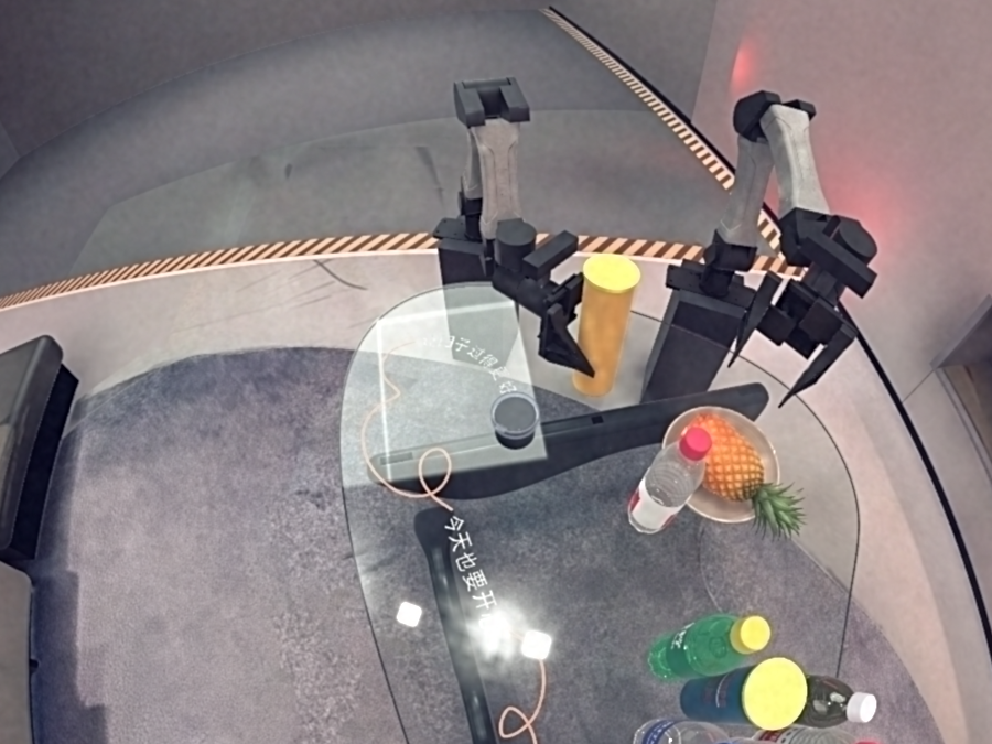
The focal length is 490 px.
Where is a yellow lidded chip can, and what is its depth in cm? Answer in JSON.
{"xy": [611, 313], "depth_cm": 59.4}
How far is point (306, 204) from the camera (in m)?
1.71
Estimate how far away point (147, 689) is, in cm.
84.0
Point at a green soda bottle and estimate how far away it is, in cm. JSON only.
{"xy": [711, 650], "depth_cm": 39.8}
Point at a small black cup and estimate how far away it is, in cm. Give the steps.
Pixel: (521, 410)
Endpoints: (515, 391), (515, 449)
Size in pixels = 449 - 391 = 58 px
Actual size: about 8.5 cm
Depth = focal length * actual size / size in pixels = 490 * 8.5 / 58 = 71.8 cm
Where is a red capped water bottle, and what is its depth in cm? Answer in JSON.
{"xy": [675, 471], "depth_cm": 51.3}
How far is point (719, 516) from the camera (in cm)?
66.1
